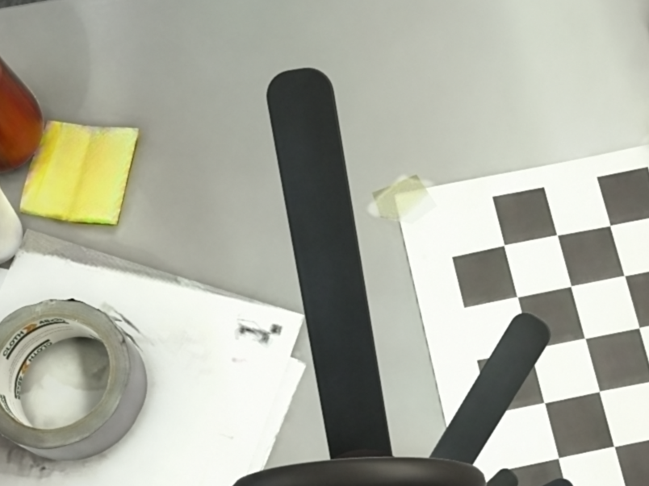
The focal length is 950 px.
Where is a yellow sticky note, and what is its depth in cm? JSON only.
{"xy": [63, 170], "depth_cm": 71.0}
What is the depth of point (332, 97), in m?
0.161
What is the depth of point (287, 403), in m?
0.671
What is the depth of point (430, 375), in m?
0.678
